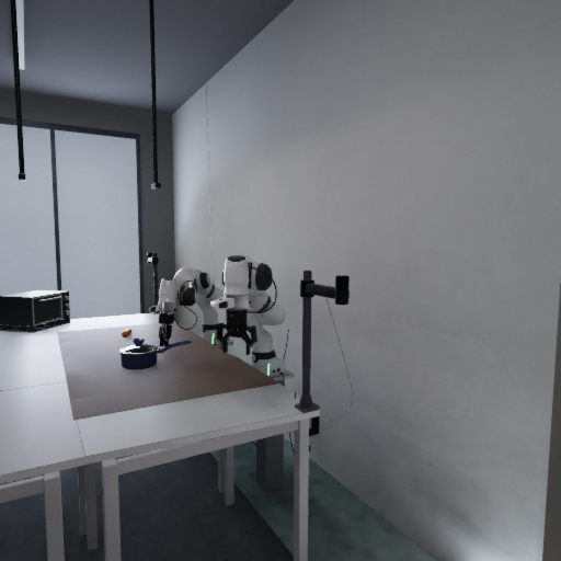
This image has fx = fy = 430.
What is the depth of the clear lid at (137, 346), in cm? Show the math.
Real size: about 13.8 cm
Endpoints: (127, 346), (156, 346)
Apparent size = 156 - 127 = 29 px
Depth = focal length * real size / apparent size = 430 * 13.8 / 29 = 204.6 cm
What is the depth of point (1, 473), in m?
1.118
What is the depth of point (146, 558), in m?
1.827
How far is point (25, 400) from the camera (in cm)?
162.9
